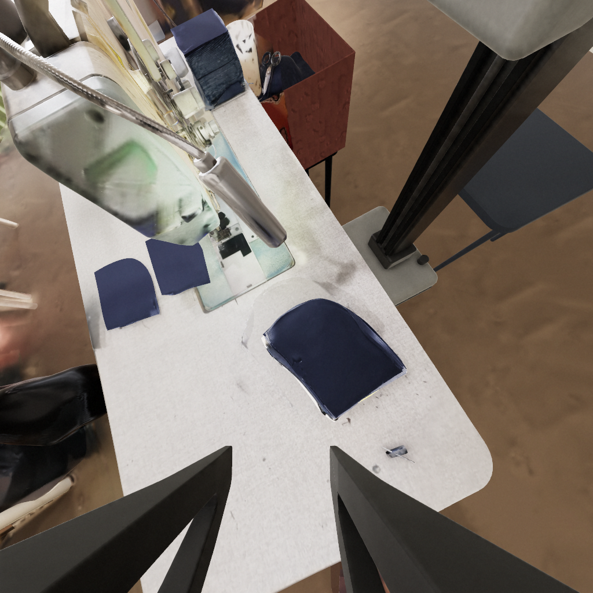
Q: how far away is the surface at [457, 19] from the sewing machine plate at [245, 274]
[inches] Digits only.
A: 15.8
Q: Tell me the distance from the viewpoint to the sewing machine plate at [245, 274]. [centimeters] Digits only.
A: 35.8
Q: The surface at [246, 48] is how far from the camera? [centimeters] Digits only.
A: 58.4
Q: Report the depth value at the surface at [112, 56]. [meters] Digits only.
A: 0.160
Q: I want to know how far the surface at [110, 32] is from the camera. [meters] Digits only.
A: 0.186
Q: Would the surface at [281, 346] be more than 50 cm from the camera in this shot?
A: nope
